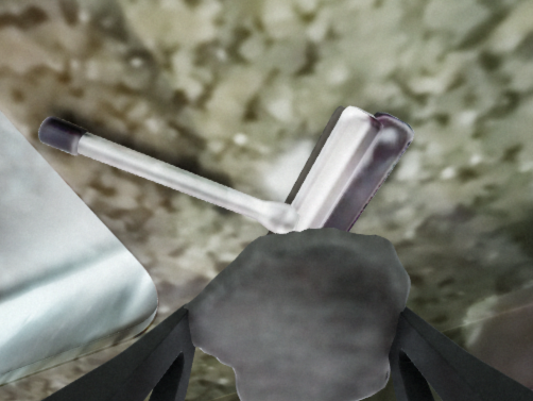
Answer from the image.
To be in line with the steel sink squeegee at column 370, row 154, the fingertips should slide 3.9 cm to the right.
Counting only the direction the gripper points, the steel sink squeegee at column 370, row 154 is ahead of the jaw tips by 7.7 cm.
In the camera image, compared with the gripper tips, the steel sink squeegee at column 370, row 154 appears higher.
